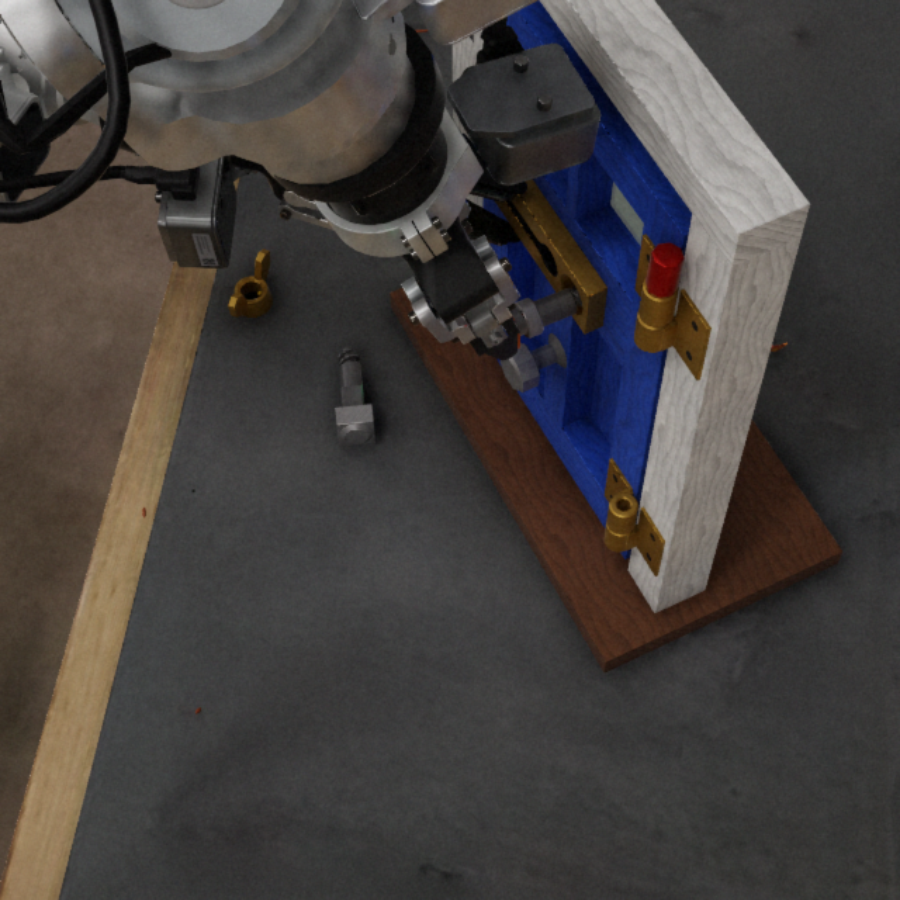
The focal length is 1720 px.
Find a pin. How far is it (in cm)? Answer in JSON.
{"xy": [664, 279], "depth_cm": 65.5}
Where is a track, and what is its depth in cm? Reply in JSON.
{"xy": [563, 270], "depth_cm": 75.7}
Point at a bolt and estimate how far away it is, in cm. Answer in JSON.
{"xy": [359, 429], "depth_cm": 92.6}
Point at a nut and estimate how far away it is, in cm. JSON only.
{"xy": [255, 283], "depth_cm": 98.6}
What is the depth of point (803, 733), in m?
0.854
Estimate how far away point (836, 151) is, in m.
1.045
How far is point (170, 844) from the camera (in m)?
0.828
